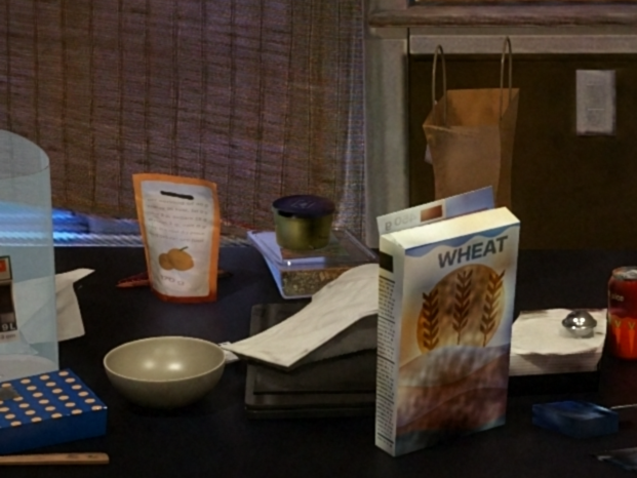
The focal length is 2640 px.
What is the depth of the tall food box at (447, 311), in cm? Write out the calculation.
Real span ≈ 31.9 cm
Opposite edges: (447, 440), (448, 197)
Apparent span = √((448 − 447)² + (440 − 197)²) = 243 px
Distance = focal length × real span ÷ apparent span = 2640 × 31.9 ÷ 243 = 346.6 cm
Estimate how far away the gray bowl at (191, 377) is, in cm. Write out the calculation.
Real span ≈ 15.5 cm
Opposite edges: (106, 372), (222, 372)
Apparent span = 222 − 106 = 116 px
Distance = focal length × real span ÷ apparent span = 2640 × 15.5 ÷ 116 = 352.8 cm
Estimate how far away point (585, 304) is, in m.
3.923
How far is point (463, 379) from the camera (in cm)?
342.6
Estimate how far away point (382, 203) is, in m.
4.743
